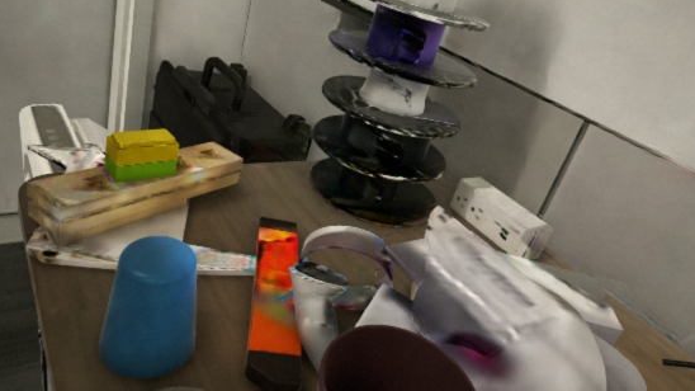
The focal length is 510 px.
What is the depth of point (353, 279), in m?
0.562
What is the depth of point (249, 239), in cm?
58.0
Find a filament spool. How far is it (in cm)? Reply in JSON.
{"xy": [364, 199], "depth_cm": 72.3}
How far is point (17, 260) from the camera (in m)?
1.410
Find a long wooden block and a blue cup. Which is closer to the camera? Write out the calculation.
Long wooden block: at (53, 206), depth ≈ 46.4 cm
Blue cup: at (146, 265), depth ≈ 36.7 cm
Depths: 36.7 < 46.4
Closer to the camera: blue cup
